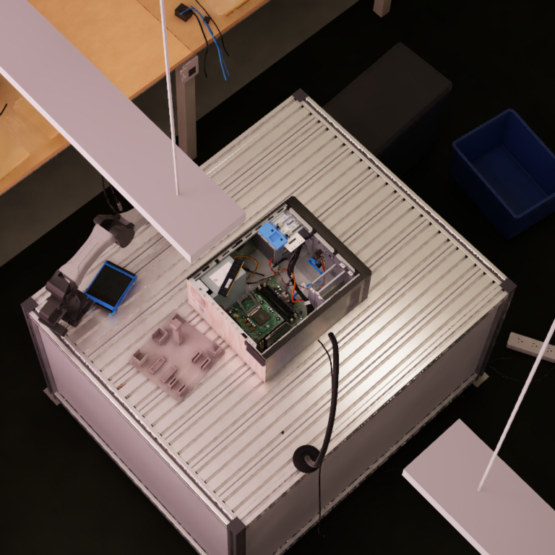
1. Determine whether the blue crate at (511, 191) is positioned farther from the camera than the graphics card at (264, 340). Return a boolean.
True
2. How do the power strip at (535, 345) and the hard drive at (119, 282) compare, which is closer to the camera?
The hard drive
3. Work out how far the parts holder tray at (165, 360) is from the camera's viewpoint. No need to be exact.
15 ft
